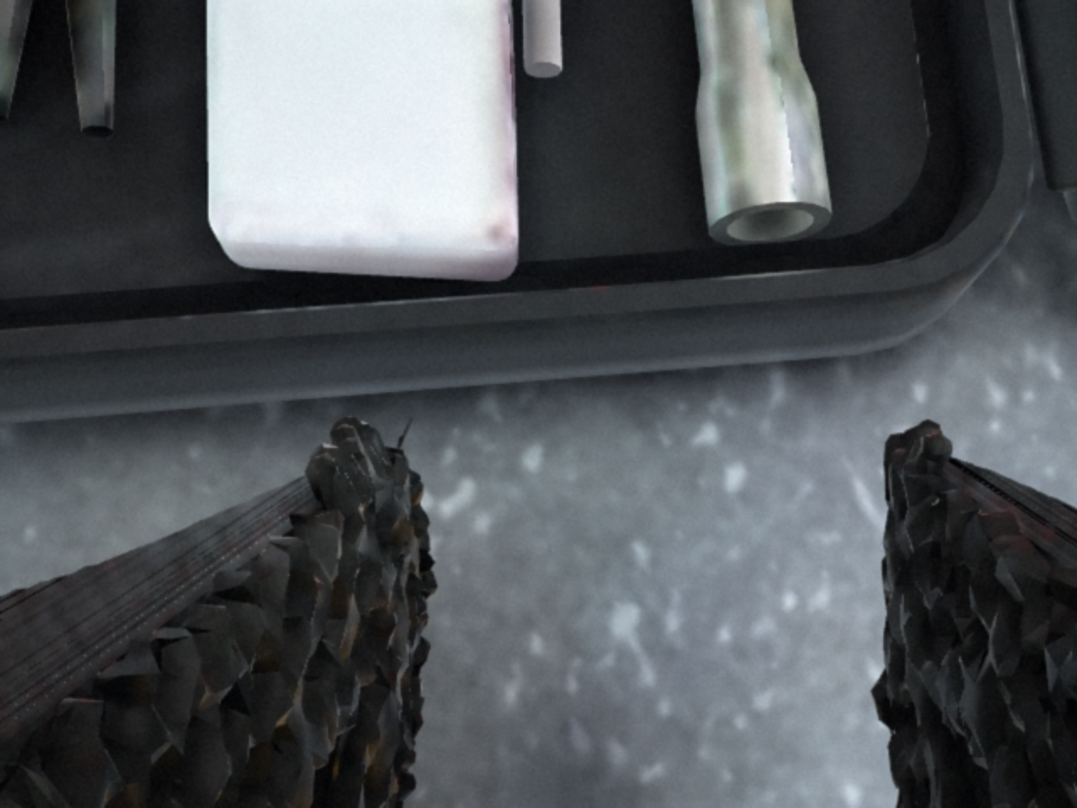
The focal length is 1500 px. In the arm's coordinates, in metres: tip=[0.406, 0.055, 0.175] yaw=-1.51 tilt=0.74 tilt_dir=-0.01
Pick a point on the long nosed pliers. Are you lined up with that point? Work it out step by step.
Long nosed pliers: at (93, 115)
Going straight down, the gripper lands at: (603, 638)
Gap right in the image ≈ -0.062 m
Gap up in the image ≈ 0.060 m
Image right, in the arm's axes = (cos(yaw), sin(yaw)) = (cos(-1.51), sin(-1.51)) = (0.061, -0.998)
Image up, in the arm's axes = (-sin(yaw), cos(yaw)) = (0.998, 0.061)
Move = gap right × image right + gap up × image up = -0.062 × (0.061, -0.998) + 0.060 × (0.998, 0.061) = (0.056, 0.066) m
Goal = tip + move = (0.406, 0.055) + (0.056, 0.066) = (0.462, 0.121) m
Distance to move = √(0.056² + 0.066²) = 0.087 m
Lined up (within 0.02 m)? 0.087 ≥ 0.02, so no
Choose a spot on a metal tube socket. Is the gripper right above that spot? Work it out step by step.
Metal tube socket: at (749, 68)
Going straight down, the gripper lands at: (603, 638)
Gap right in the image ≈ 0.016 m
Gap up in the image ≈ 0.065 m
Image right, in the arm's axes = (cos(yaw), sin(yaw)) = (cos(-1.51), sin(-1.51)) = (0.061, -0.998)
Image up, in the arm's axes = (-sin(yaw), cos(yaw)) = (0.998, 0.061)
Move = gap right × image right + gap up × image up = 0.016 × (0.061, -0.998) + 0.065 × (0.998, 0.061) = (0.066, -0.012) m
Goal = tip + move = (0.406, 0.055) + (0.066, -0.012) = (0.472, 0.043) m
Distance to move = √(0.066² + (-0.012)²) = 0.067 m
Lined up (within 0.02 m)? 0.067 ≥ 0.02, so no
